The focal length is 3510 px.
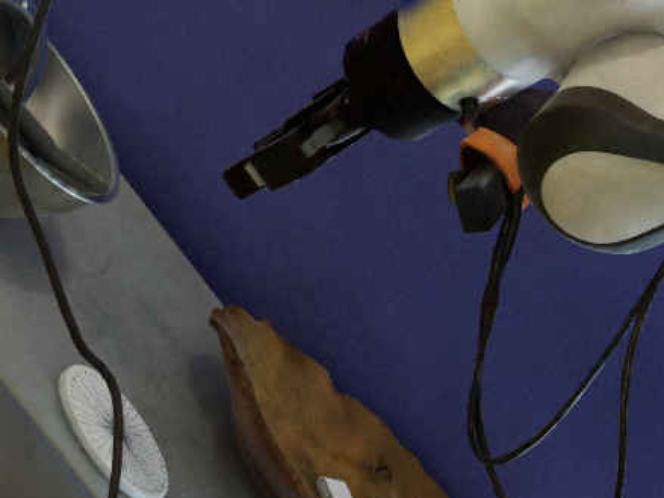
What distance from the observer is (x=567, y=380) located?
263.3 centimetres

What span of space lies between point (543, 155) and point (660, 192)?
7.0 centimetres

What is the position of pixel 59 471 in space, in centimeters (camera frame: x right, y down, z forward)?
(-17.1, 14.0, 220.6)

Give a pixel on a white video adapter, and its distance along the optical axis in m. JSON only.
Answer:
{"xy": [339, 492], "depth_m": 2.535}

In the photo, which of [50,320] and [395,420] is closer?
[50,320]

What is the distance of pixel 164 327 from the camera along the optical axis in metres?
2.494

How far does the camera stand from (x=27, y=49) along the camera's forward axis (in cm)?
172.5

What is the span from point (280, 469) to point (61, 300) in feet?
2.181

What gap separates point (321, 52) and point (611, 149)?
637 millimetres

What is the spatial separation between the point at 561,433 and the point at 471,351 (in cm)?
9.3

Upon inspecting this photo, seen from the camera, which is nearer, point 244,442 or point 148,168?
point 244,442

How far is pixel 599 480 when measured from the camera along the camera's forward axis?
2.654 meters

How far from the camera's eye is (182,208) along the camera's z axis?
2629mm

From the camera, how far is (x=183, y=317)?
254.2cm

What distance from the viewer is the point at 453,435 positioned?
265.7 cm

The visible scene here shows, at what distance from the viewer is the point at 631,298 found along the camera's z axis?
2607 millimetres

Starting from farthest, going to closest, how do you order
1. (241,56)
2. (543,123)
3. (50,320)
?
(241,56) > (50,320) > (543,123)

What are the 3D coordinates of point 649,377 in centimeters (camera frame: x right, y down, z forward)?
(23.8, 9.6, 262.4)
